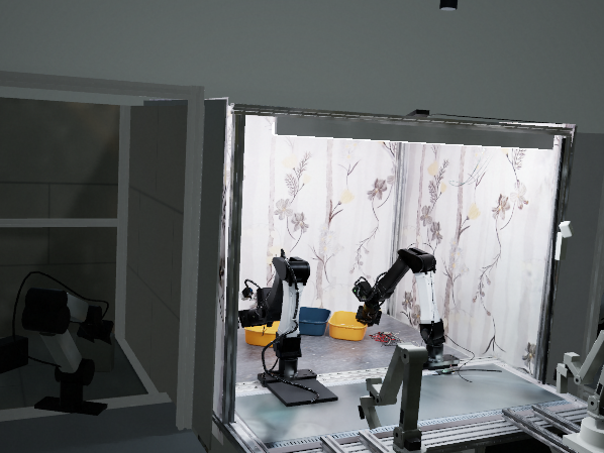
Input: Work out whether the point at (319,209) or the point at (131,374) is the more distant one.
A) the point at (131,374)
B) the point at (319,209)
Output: B
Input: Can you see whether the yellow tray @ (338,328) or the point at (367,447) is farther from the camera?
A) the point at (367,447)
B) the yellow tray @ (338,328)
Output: B
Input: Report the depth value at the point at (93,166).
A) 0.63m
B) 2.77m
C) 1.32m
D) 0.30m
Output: B
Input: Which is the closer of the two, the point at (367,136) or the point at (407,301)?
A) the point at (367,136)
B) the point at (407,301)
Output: A
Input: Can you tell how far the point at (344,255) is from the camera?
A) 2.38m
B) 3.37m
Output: B
